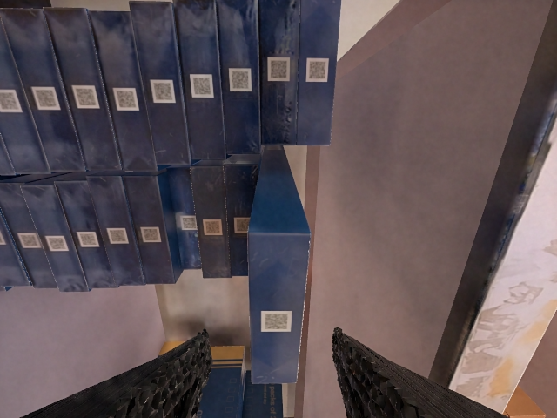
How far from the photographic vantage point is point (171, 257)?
0.20 m

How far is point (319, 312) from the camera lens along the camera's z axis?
1.504 ft

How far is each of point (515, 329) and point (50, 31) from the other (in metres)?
0.28

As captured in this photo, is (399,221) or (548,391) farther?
(548,391)

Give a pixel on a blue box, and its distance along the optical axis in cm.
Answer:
[207,235], 19.3 cm

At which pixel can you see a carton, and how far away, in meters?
(200, 62), 0.154 meters

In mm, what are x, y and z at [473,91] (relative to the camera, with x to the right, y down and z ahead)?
(93, -56, 110)

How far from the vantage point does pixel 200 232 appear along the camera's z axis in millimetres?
192

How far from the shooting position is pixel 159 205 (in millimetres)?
185

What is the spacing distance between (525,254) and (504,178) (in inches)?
1.01

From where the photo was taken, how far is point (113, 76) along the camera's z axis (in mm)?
155

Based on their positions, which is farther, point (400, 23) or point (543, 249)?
point (400, 23)

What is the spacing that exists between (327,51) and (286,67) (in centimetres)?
2.9

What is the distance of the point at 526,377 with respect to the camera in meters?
0.43

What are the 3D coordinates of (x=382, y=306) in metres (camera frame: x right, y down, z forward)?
(0.090, 0.085, 0.201)

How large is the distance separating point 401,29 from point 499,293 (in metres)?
0.17

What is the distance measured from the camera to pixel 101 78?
6.11 inches

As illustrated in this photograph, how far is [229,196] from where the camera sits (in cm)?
18.1

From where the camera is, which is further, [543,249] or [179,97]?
[179,97]
